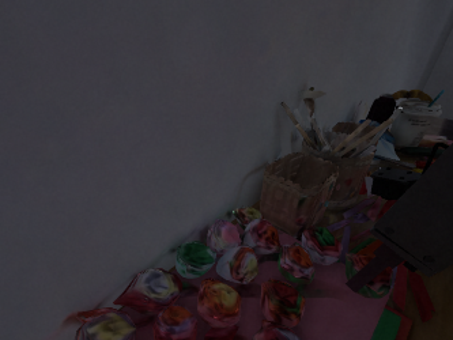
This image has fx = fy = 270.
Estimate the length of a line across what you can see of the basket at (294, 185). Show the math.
True span ≈ 13.5 cm
Edge pixels: (281, 230), (308, 153)
Apparent span = √((308 - 281)² + (230 - 153)²) = 82 px
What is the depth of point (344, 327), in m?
0.278
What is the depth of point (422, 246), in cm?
16.0
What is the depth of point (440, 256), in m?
0.154
